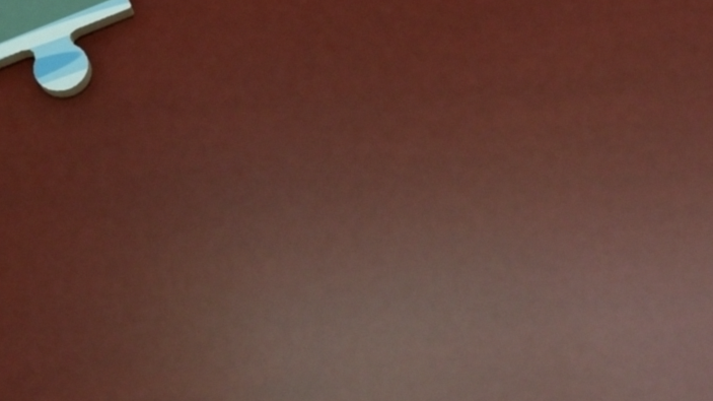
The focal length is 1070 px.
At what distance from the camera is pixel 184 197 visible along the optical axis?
177 mm

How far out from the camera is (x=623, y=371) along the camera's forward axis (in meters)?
0.165

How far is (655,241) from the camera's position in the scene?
0.563 feet

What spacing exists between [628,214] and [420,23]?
1.92 inches

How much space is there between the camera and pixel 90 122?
0.182 meters

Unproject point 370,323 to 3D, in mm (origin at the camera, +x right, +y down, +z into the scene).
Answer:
(2, 19, 169)

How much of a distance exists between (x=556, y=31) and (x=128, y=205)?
0.257 ft

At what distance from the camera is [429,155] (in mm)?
178

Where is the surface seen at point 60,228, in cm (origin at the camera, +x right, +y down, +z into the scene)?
(-4.8, 0.5, 17.6)

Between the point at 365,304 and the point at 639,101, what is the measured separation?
58mm

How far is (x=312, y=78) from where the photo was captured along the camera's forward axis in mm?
183

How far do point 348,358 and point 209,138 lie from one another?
0.144ft

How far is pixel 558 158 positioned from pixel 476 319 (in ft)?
0.101

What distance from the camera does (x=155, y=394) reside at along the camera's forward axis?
0.166m

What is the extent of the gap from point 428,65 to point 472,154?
1.8 cm

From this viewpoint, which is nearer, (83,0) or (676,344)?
(676,344)

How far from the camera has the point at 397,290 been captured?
17.0 centimetres

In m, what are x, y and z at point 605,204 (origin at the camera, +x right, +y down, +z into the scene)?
(0.041, 0.001, 0.174)

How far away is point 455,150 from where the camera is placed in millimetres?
178
